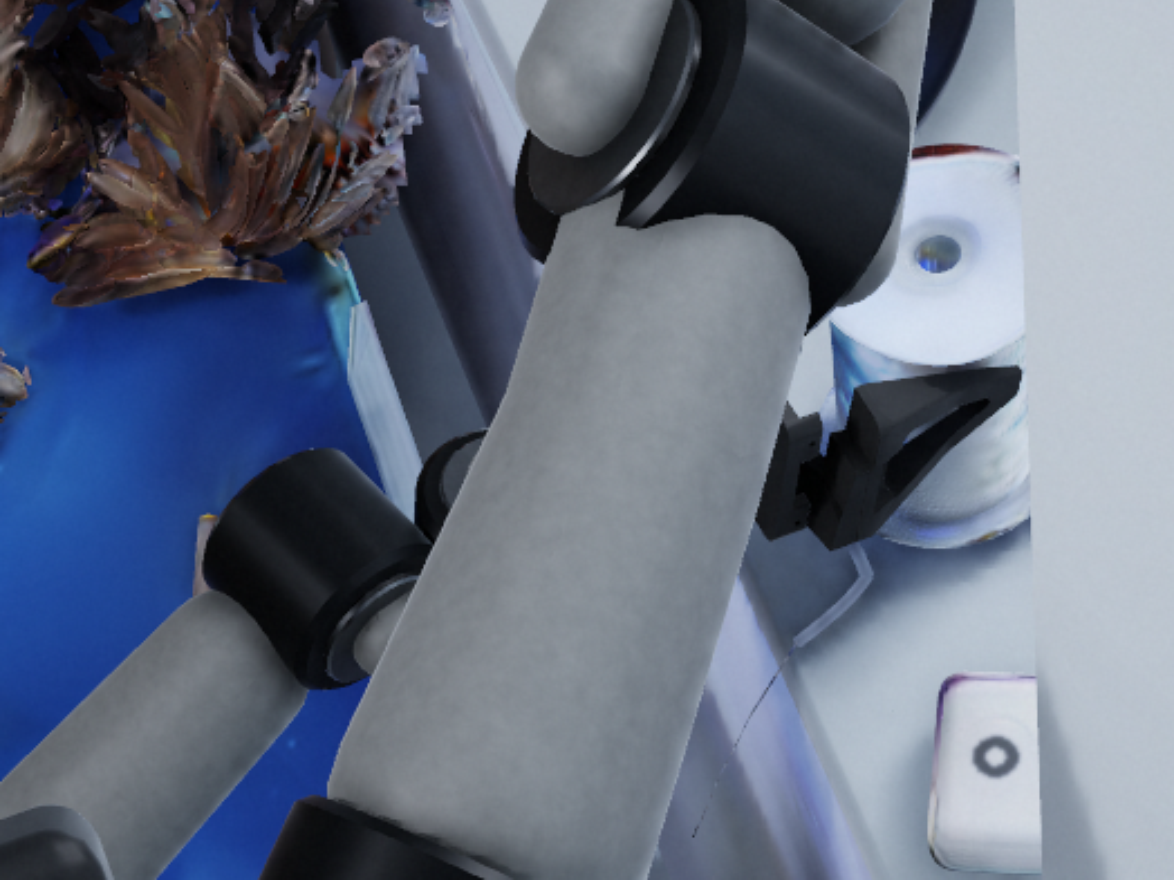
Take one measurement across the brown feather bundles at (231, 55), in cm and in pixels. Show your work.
Physical span ≈ 18.5 cm
Opposite edges: (34, 55), (425, 55)
Apparent span = 425 − 34 = 391 px
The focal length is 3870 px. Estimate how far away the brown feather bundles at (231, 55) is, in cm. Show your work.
Distance from the camera = focal length × physical span / apparent span = 3870 × 18.5 / 391 = 183.1 cm
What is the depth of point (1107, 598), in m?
0.876
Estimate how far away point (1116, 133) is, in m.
0.722
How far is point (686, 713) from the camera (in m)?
0.920
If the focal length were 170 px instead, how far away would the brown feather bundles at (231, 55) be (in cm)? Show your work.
Distance from the camera = focal length × physical span / apparent span = 170 × 18.5 / 391 = 8.0 cm
